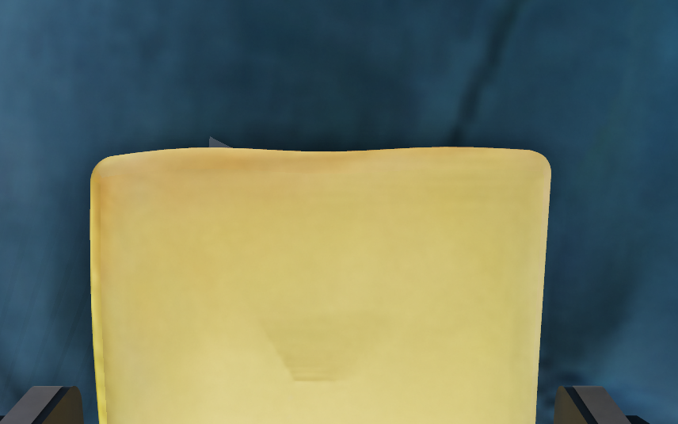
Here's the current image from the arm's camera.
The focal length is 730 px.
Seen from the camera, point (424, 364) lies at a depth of 10.7 cm.
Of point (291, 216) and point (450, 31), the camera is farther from point (450, 31).
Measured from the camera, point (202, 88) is 13.2 cm away.
